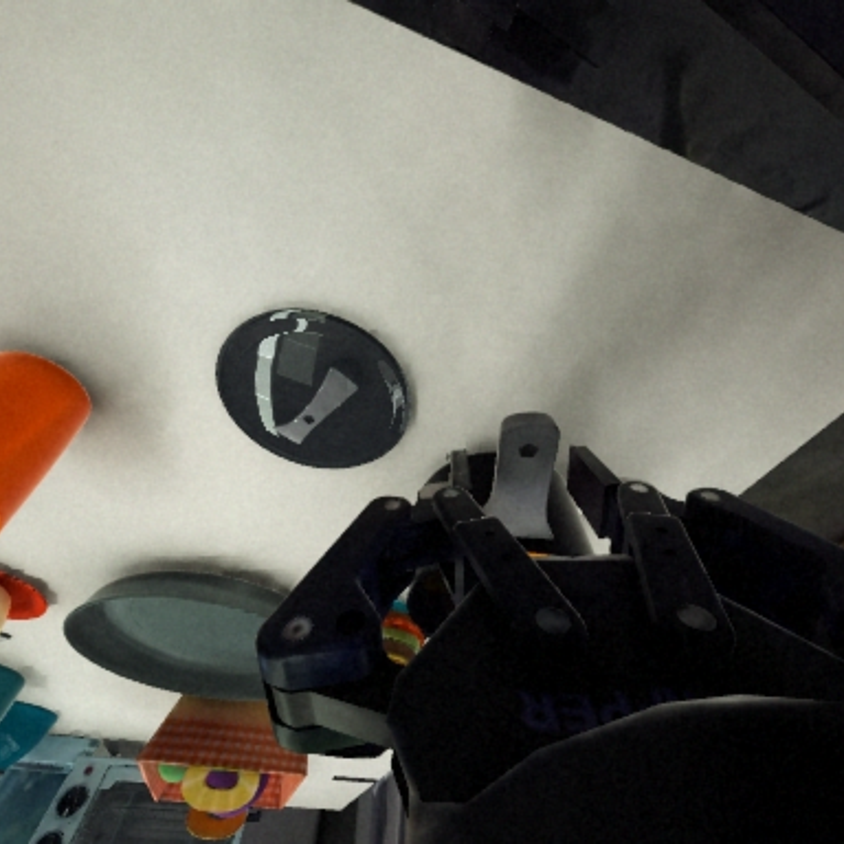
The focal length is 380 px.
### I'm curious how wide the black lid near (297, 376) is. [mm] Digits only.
108

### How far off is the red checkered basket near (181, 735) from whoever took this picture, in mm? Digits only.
433

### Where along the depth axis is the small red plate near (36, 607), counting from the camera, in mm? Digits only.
381

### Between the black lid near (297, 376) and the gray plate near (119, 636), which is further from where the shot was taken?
gray plate

